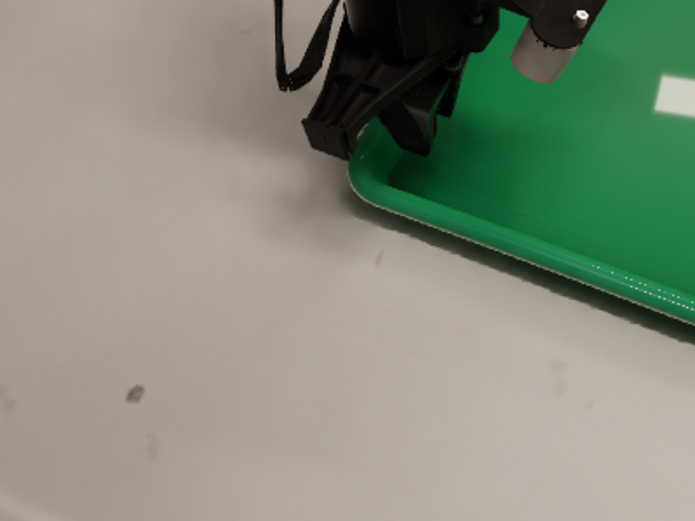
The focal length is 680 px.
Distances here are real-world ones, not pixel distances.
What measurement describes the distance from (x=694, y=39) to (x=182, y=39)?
1.169 ft

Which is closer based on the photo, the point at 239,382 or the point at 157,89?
the point at 239,382

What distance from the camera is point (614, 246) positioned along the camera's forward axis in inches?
14.06

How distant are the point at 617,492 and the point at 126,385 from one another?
0.828ft

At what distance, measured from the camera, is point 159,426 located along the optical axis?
0.366 metres

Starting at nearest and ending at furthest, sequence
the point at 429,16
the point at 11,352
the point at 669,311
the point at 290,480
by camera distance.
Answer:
1. the point at 429,16
2. the point at 669,311
3. the point at 290,480
4. the point at 11,352

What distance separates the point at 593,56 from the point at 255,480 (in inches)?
12.61

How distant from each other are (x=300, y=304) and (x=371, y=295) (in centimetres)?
4.0

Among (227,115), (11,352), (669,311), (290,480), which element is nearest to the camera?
(669,311)

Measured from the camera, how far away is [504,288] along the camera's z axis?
14.23 inches

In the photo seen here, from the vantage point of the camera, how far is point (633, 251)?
35.4 cm

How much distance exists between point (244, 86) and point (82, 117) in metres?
0.115

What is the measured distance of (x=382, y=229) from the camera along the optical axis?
0.393 metres

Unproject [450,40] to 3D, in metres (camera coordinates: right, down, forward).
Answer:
(0.045, -0.097, 0.291)

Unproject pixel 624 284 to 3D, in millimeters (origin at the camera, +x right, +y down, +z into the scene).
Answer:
(134, 12, 321)

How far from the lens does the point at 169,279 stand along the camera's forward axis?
0.406m

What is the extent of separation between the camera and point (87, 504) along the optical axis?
0.355 m

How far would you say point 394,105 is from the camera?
0.349m

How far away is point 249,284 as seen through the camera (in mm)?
394

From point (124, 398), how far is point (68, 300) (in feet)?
0.246

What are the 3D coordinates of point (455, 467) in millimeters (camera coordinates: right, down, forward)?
(51, 97, 326)

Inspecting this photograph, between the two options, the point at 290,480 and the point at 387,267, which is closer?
the point at 290,480
